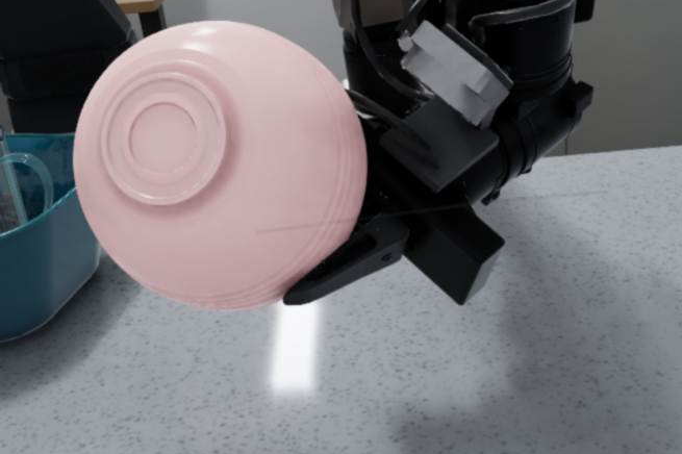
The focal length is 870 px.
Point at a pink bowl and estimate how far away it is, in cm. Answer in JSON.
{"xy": [171, 141], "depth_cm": 37.6}
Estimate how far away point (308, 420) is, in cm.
51.1
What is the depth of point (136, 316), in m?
0.626
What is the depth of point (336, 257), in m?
0.432
